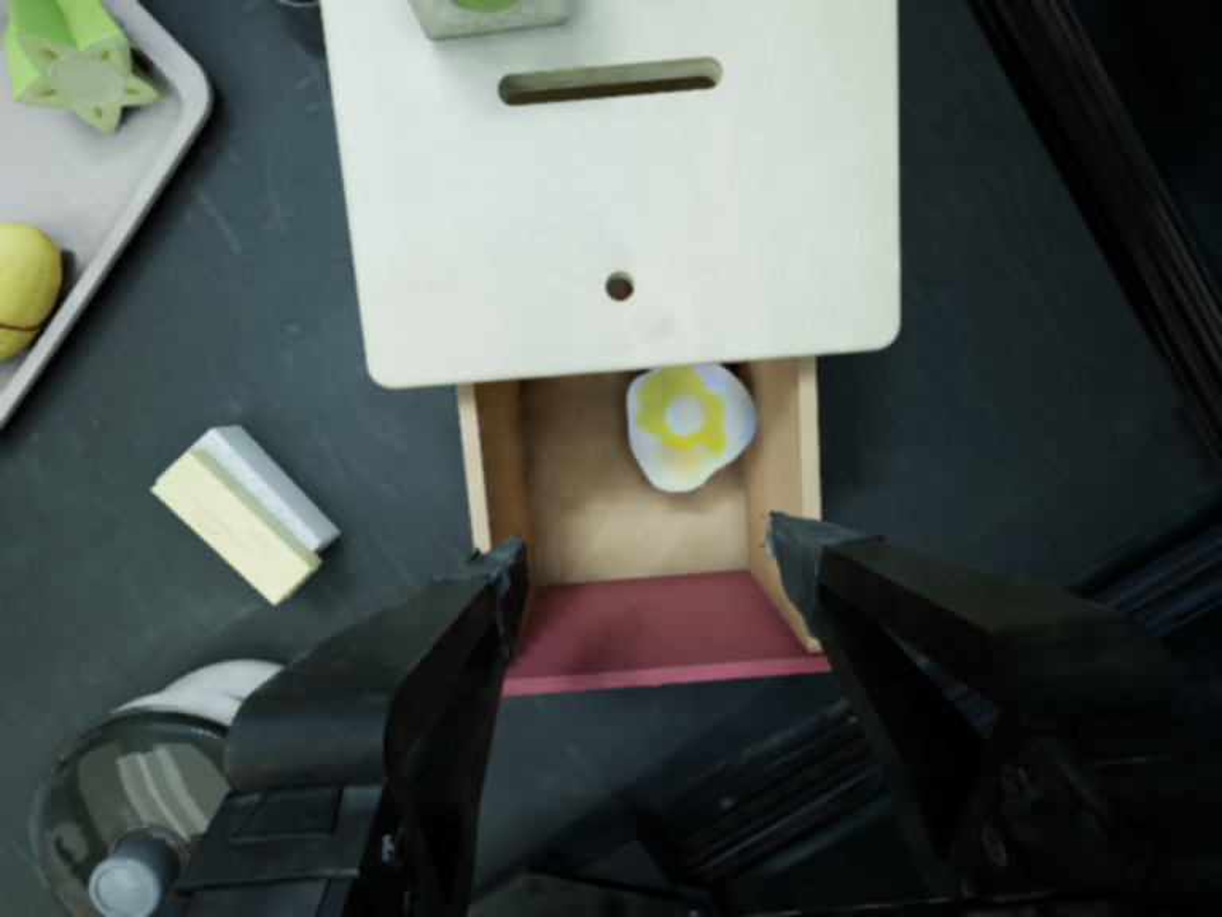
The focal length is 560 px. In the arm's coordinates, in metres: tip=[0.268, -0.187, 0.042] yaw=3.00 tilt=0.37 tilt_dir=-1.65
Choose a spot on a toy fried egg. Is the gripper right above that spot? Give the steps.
Toy fried egg: at (692, 401)
Where the gripper would land: (630, 472)
Offset right in the image ~ 0.027 m
Offset up in the image ~ 0.031 m
Image right, in the arm's axes = (cos(yaw), sin(yaw)) = (cos(3.00), sin(3.00)) = (-0.990, 0.141)
Image up, in the arm's axes = (-sin(yaw), cos(yaw)) = (-0.141, -0.990)
Move = offset right * image right + offset up * image up = 0.027 * (-0.990, 0.141) + 0.031 * (-0.141, -0.990) = (-0.031, -0.027) m
New position = tip + move = (0.268, -0.187) + (-0.031, -0.027) = (0.237, -0.214) m
Length of the move = sqrt((-0.031)**2 + (-0.027)**2) = 0.041 m
Lined up (within 0.02 m)? 0.041 >= 0.02, so no
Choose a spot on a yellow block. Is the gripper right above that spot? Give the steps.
Yellow block: at (258, 553)
Where the gripper would land: (630, 472)
Offset right in the image ~ -0.167 m
Offset up in the image ~ -0.021 m
Image right, in the arm's axes = (cos(yaw), sin(yaw)) = (cos(3.00), sin(3.00)) = (-0.990, 0.141)
Image up, in the arm's axes = (-sin(yaw), cos(yaw)) = (-0.141, -0.990)
Move = offset right * image right + offset up * image up = -0.167 * (-0.990, 0.141) + (-0.021) * (-0.141, -0.990) = (0.168, -0.003) m
New position = tip + move = (0.268, -0.187) + (0.168, -0.003) = (0.436, -0.190) m
Length of the move = sqrt(0.168**2 + (-0.003)**2) = 0.168 m
Lined up (within 0.02 m)? 0.168 >= 0.02, so no
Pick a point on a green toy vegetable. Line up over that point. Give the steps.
Green toy vegetable: at (81, 72)
Where the gripper would land: (630, 472)
Offset right in the image ~ -0.206 m
Offset up in the image ~ 0.180 m
Image right, in the arm's axes = (cos(yaw), sin(yaw)) = (cos(3.00), sin(3.00)) = (-0.990, 0.141)
Image up, in the arm's axes = (-sin(yaw), cos(yaw)) = (-0.141, -0.990)
Move = offset right * image right + offset up * image up = -0.206 * (-0.990, 0.141) + 0.180 * (-0.141, -0.990) = (0.179, -0.207) m
New position = tip + move = (0.268, -0.187) + (0.179, -0.207) = (0.447, -0.394) m
Length of the move = sqrt(0.179**2 + (-0.207)**2) = 0.274 m
Lined up to begin with (within 0.02 m)? 0.274 >= 0.02, so no
